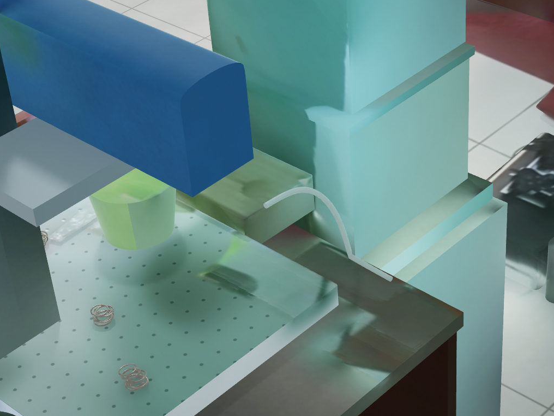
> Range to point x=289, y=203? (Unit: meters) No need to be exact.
1.6
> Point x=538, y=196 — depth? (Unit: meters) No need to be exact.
2.7
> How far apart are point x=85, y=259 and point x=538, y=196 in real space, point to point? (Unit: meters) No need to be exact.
1.4
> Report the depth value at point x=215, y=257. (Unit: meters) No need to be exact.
1.5
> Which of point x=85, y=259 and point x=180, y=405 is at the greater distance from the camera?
point x=85, y=259
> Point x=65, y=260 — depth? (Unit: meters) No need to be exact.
1.5
